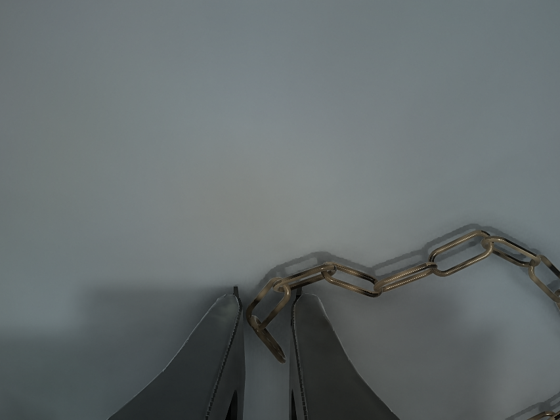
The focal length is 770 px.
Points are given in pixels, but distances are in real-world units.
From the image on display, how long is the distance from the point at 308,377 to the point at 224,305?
0.03 meters

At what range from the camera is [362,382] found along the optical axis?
0.351 feet

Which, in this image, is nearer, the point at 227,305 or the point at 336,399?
the point at 336,399

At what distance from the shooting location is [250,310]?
0.14 m

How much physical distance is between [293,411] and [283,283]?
0.87 inches

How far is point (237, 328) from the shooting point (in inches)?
5.13

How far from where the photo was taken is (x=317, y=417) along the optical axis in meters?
0.10

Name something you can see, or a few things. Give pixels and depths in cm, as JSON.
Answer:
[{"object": "chain bracelet", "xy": [274, 283], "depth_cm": 13.7}]

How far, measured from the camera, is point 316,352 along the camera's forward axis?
0.12 meters

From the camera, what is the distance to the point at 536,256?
0.14 meters

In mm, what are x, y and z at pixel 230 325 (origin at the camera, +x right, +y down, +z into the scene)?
(-8, 19, 128)

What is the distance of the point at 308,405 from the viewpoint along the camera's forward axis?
10.1cm

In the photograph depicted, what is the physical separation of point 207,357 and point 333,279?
3.0 cm

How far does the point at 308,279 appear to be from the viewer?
13.9cm

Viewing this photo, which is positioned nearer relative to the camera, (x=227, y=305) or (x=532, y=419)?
(x=227, y=305)

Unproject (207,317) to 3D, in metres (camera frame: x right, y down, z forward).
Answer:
(-0.013, 0.018, 0.132)
